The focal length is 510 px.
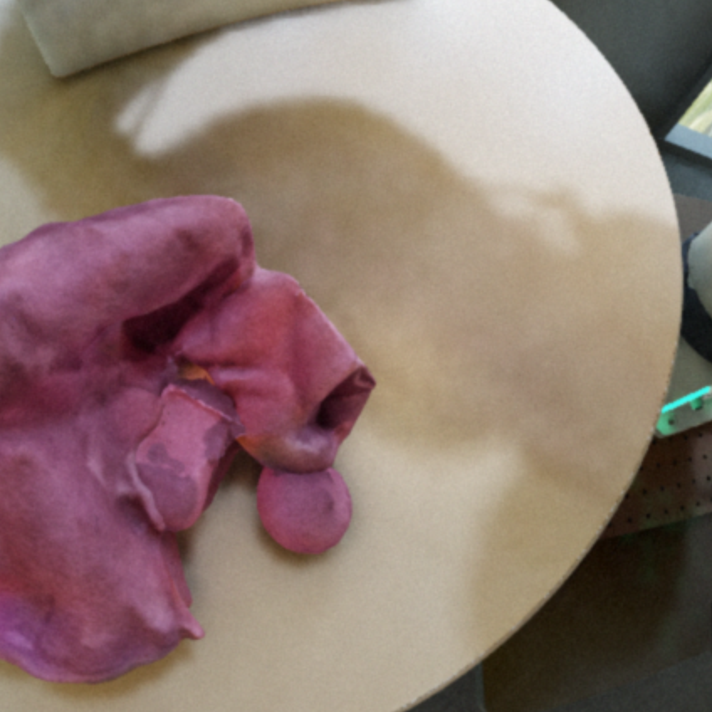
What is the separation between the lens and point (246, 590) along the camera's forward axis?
0.206 m

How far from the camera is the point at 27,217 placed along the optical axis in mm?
257

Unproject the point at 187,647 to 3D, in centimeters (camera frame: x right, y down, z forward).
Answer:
(-7.6, 13.0, 19.2)

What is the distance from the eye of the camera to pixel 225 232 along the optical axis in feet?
0.567

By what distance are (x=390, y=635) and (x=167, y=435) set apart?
133 millimetres

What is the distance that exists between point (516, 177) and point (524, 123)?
62 millimetres

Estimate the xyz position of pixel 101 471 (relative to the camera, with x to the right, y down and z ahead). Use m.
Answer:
(-0.083, 0.038, 0.148)

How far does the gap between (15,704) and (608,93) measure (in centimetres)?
60.6

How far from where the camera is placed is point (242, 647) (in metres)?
0.196

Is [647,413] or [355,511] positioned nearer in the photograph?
[355,511]

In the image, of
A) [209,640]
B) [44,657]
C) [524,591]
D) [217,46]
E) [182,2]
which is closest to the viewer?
[44,657]

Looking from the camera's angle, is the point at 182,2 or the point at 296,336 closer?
the point at 296,336

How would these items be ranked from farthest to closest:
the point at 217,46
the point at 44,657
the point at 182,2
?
the point at 217,46 > the point at 182,2 > the point at 44,657

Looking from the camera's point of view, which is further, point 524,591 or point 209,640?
point 524,591

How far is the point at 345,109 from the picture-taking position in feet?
1.039

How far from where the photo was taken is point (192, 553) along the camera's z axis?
0.208 metres

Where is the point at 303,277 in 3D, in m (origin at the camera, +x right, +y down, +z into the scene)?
(-0.028, -0.041, 0.265)

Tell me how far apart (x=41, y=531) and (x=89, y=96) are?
0.315m

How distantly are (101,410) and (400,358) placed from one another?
145mm

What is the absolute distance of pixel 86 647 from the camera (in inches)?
4.98

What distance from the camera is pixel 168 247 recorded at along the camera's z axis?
156 mm

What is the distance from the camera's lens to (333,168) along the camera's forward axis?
29.5cm

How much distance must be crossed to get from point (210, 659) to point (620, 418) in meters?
0.247
